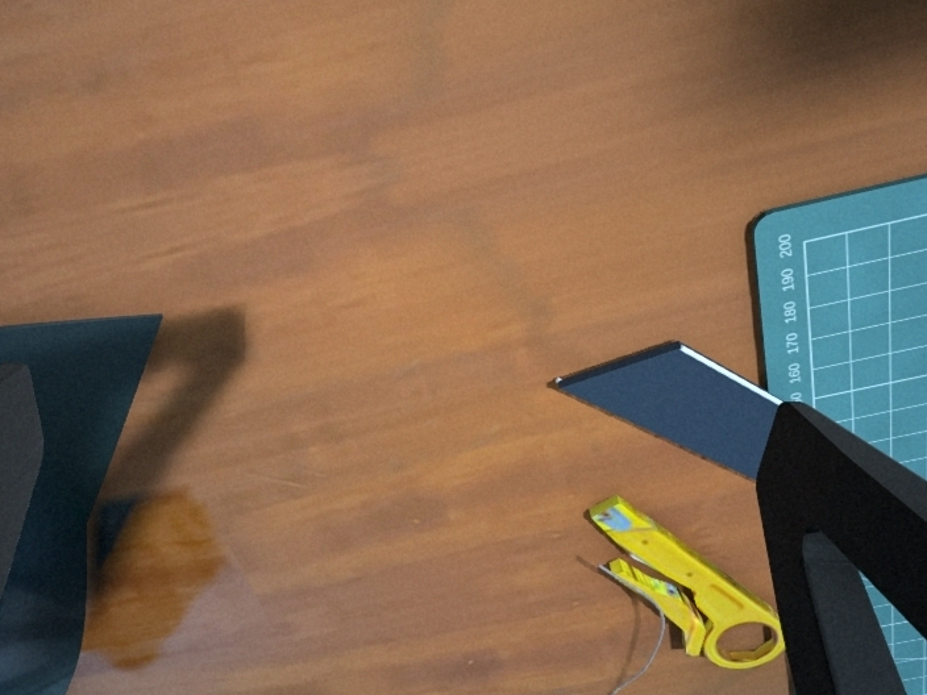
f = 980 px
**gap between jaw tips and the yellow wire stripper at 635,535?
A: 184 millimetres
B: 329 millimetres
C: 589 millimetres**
A

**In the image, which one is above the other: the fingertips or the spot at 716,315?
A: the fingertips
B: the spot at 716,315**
B

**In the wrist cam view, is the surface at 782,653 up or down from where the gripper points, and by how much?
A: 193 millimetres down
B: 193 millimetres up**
A

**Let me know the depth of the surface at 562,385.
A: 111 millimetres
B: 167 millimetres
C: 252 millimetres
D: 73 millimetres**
C

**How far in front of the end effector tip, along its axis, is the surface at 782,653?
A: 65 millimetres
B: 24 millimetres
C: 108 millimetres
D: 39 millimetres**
C

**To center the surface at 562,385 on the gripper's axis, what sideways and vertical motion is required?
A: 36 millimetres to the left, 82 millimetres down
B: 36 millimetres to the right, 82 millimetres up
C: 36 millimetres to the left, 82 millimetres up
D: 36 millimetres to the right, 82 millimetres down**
D

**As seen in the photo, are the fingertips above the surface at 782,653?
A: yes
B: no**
A

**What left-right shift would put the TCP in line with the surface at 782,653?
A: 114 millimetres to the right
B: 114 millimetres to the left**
A

